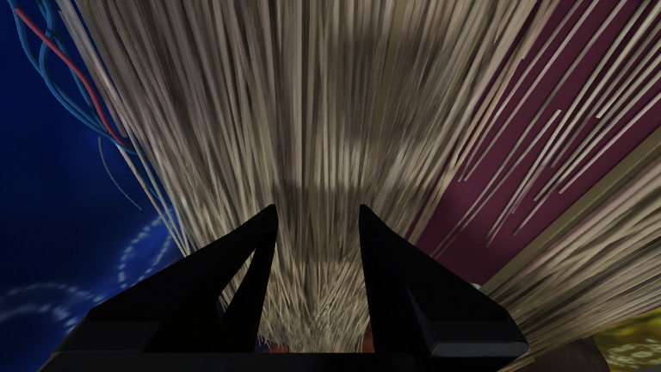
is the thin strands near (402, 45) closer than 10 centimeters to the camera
yes
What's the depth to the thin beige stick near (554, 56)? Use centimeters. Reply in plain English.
Along the camera's viewing axis, the thin beige stick near (554, 56) is 8.1 centimeters out.
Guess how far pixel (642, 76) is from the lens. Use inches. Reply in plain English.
Pixel (642, 76) lies at roughly 3.1 inches from the camera.
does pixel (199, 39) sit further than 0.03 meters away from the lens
yes
